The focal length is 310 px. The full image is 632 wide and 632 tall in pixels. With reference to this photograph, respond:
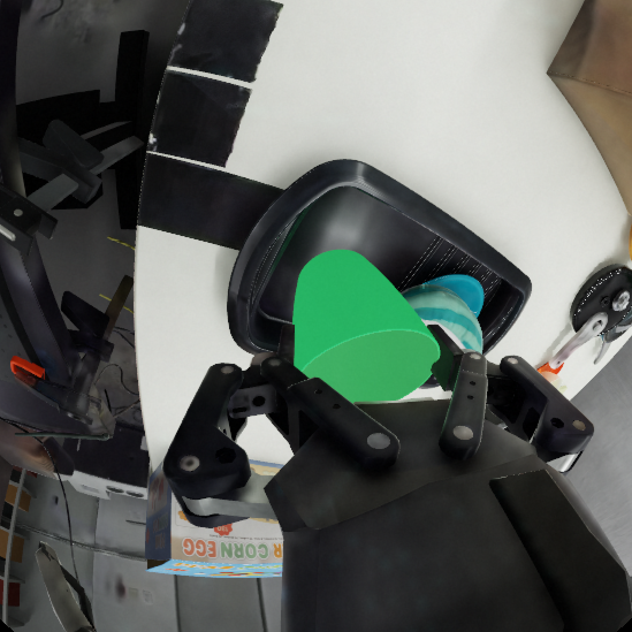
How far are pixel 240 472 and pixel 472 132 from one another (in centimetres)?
22.0

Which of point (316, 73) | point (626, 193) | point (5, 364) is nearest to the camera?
point (316, 73)

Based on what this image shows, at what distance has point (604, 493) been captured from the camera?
1.749 feet

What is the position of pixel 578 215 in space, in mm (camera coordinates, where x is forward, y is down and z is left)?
(213, -94, -258)

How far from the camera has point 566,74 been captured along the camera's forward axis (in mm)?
109

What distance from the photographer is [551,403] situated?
0.09 m

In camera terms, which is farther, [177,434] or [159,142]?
[159,142]

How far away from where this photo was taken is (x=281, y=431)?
116 mm

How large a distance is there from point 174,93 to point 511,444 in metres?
0.21

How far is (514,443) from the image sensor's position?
0.08 m

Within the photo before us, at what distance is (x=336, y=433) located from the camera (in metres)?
0.08

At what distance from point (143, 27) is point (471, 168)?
37.64 inches

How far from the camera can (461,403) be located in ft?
0.29

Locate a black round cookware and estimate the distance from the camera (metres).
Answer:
(604,303), 0.270 metres

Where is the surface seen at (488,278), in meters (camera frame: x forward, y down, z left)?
(0.245, -0.033, -0.155)

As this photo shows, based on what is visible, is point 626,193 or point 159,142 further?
point 626,193

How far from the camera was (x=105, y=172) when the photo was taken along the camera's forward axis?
2.460ft

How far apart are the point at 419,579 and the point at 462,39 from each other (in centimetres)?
22.9
